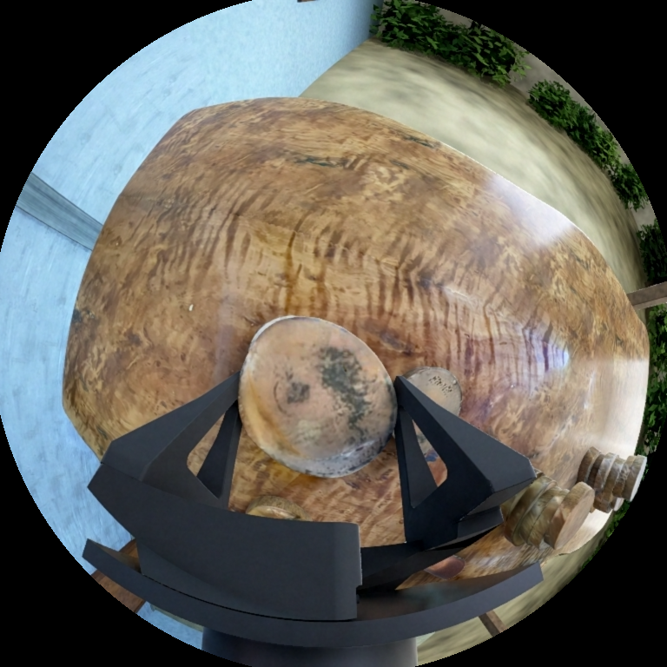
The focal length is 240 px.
How far away from the viewer does the point at (247, 467) sit? Use a full sentence. Answer: The range from the camera to the point at (247, 467) is 7.2 inches.
What's the depth to the point at (236, 501)? Use a full sentence. Answer: The camera sees the point at (236, 501) at a depth of 7.0 inches.
Which of these two is further from the camera: the point at (460, 257), the point at (108, 449)? Use a full sentence. Answer: When the point at (460, 257) and the point at (108, 449) are compared by camera distance, the farther is the point at (460, 257).
I'd like to know which is nearer the camera: the point at (411, 507) or the point at (597, 314). Use a full sentence. Answer: In the comparison between the point at (411, 507) and the point at (597, 314), the closer to the camera is the point at (411, 507).
In this picture, how far from the camera is the point at (150, 190)? Use a full sentence. Answer: The camera is separated from the point at (150, 190) by 8.4 inches.
